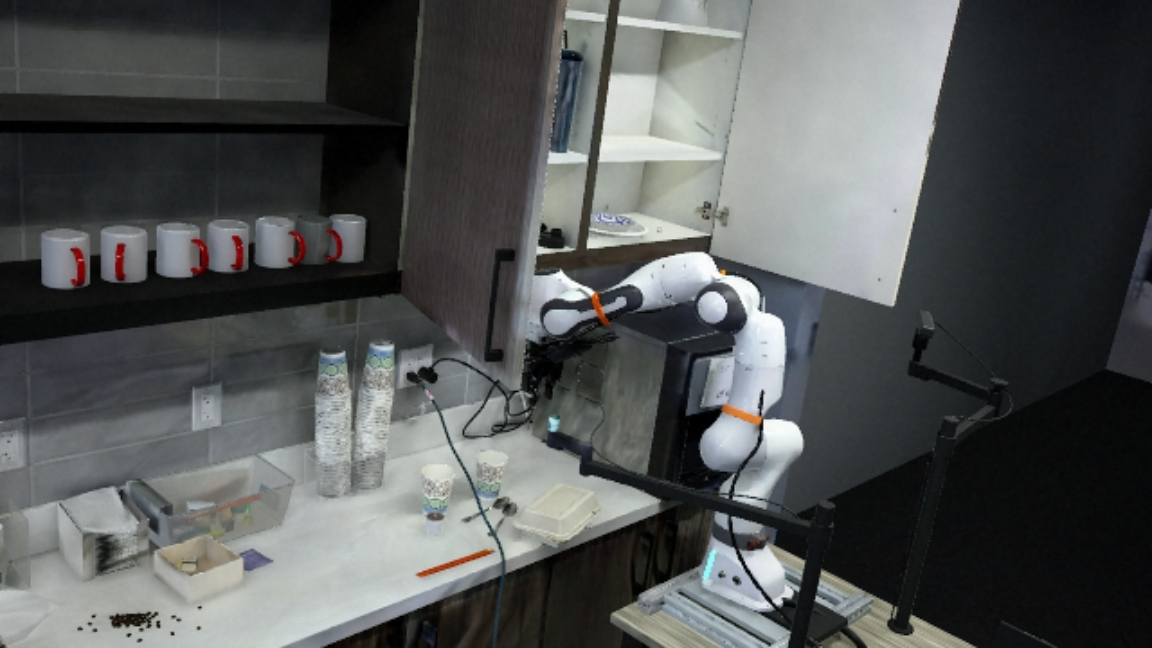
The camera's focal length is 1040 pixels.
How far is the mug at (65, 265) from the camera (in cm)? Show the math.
Real size ≈ 11.8 cm
Edge pixels: (65, 229), (65, 289)
Size in the image = 289 - 229 = 60 px
Distance from the camera = focal length × real size / size in the image = 1040 × 11.8 / 60 = 204.5 cm
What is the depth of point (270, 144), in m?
2.401
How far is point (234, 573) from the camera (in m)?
2.229
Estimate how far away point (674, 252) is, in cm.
307.9
